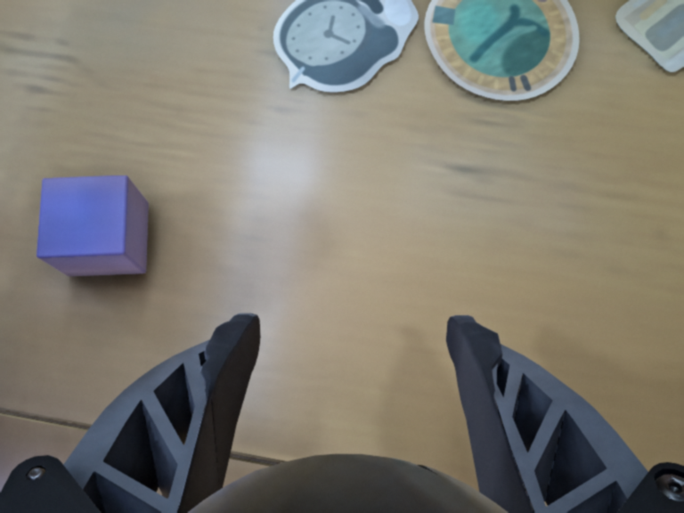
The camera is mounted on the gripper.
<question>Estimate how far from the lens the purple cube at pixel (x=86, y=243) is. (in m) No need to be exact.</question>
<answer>0.23 meters</answer>
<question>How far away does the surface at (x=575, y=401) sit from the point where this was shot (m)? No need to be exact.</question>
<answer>0.13 meters</answer>
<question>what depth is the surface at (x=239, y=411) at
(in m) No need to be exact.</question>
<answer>0.15 meters</answer>
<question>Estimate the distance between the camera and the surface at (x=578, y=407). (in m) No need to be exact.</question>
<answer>0.12 meters</answer>
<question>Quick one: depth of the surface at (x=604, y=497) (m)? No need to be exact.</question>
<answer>0.11 meters</answer>
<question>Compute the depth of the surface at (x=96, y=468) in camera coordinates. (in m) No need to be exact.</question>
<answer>0.11 meters</answer>
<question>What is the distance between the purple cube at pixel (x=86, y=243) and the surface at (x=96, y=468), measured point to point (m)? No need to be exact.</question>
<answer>0.14 meters</answer>
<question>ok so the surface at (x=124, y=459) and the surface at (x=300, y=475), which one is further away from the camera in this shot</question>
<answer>the surface at (x=124, y=459)</answer>
